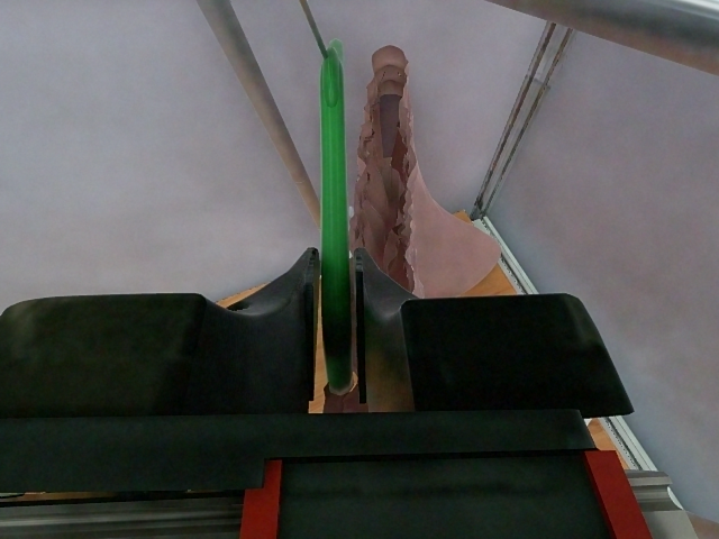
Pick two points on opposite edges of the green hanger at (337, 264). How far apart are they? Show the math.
True size: about 16.7 cm
Opposite edges: (322, 41), (346, 392)
Apparent size = sqrt((346 - 322)^2 + (392 - 41)^2) = 352 px
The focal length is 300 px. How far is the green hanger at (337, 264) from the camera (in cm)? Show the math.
Distance = focal length * true size / apparent size = 300 * 16.7 / 352 = 14.2 cm
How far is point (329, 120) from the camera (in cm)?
14.8
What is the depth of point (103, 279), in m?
0.49
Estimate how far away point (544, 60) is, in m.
0.40
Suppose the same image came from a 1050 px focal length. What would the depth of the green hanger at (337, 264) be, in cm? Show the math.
Distance = focal length * true size / apparent size = 1050 * 16.7 / 352 = 49.8 cm
